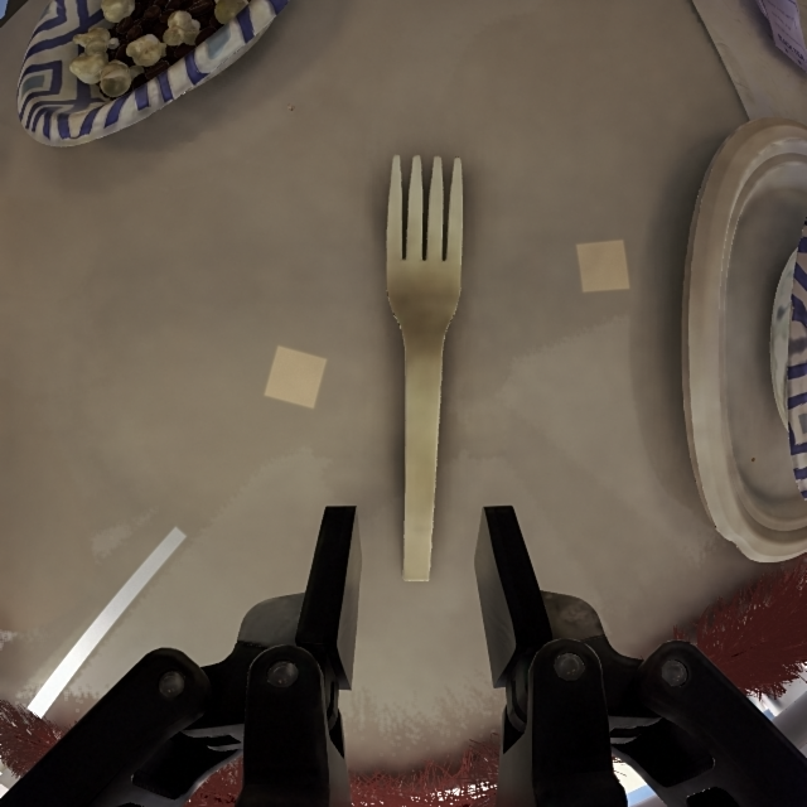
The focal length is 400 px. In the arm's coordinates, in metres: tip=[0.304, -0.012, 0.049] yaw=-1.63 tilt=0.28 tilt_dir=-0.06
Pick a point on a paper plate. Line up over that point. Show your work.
Paper plate: pixel (687, 269)
Going straight down, the gripper lands at: (414, 480)
Error right in the picture ≈ 0.094 m
Error up in the picture ≈ 0.075 m
Picture right, in the arm's axes = (cos(yaw), sin(yaw)) = (cos(-1.63), sin(-1.63)) = (-0.059, -0.998)
Picture up, in the arm's axes = (-sin(yaw), cos(yaw)) = (0.998, -0.059)
Move = error right × picture right + error up × picture up = 0.094 × (-0.059, -0.998) + 0.075 × (0.998, -0.059) = (0.069, -0.098) m
Goal = tip + move = (0.304, -0.012) + (0.069, -0.098) = (0.373, -0.110) m
Length of the move = √(0.069² + (-0.098)²) = 0.120 m
Already lined up (within 0.02 m)? 0.120 ≥ 0.02, so no
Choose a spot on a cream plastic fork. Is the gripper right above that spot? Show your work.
Cream plastic fork: pixel (428, 308)
Going straight down, the gripper lands at: (414, 480)
Error right in the picture ≈ 0.005 m
Error up in the picture ≈ 0.056 m
Picture right, in the arm's axes = (cos(yaw), sin(yaw)) = (cos(-1.63), sin(-1.63)) = (-0.059, -0.998)
Picture up, in the arm's axes = (-sin(yaw), cos(yaw)) = (0.998, -0.059)
Move = error right × picture right + error up × picture up = 0.005 × (-0.059, -0.998) + 0.056 × (0.998, -0.059) = (0.056, -0.008) m
Goal = tip + move = (0.304, -0.012) + (0.056, -0.008) = (0.360, -0.020) m
Length of the move = √(0.056² + (-0.008)²) = 0.057 m
Lined up (within 0.02 m)? 0.057 ≥ 0.02, so no
